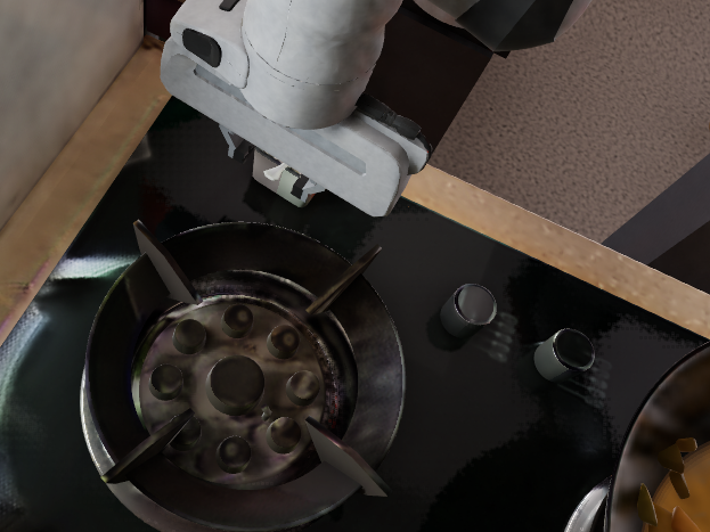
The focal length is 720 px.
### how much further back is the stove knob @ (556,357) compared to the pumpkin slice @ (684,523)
It's 5.0 inches farther away.

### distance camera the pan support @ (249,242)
23.0 inches, roughly.

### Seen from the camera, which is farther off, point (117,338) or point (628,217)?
Point (628,217) is farther.

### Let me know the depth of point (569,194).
70.1 inches from the camera.

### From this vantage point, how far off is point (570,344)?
24.6 inches from the camera.

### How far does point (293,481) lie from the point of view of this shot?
Maybe 20.6 inches.

